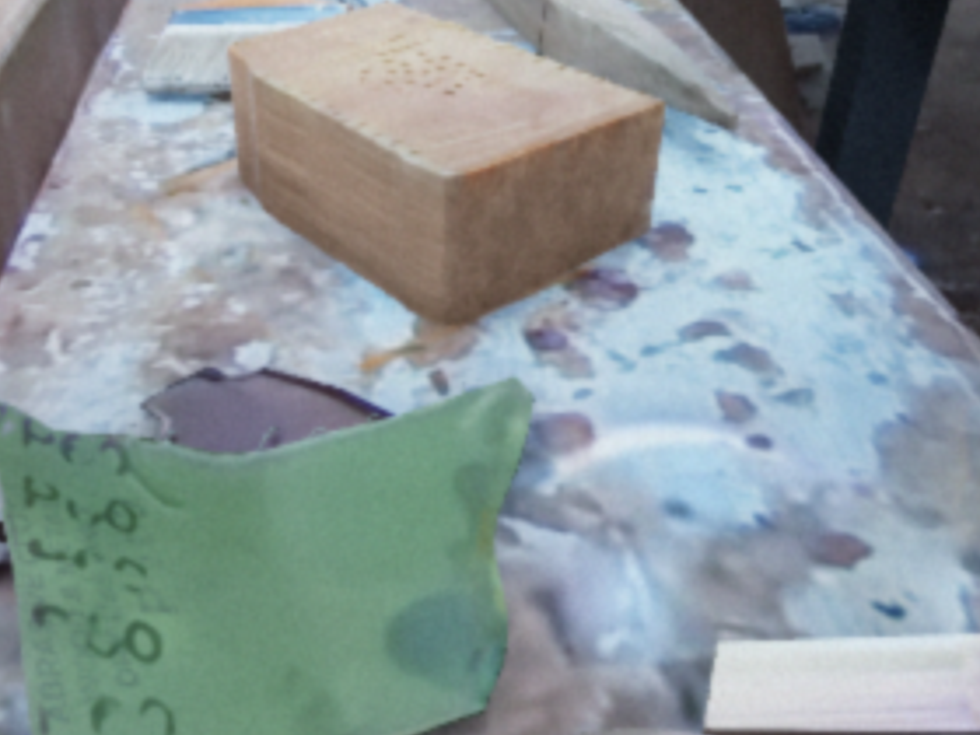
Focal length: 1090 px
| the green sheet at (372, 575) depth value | 7.3 in. |
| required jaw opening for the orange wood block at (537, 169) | 4.5 in. |
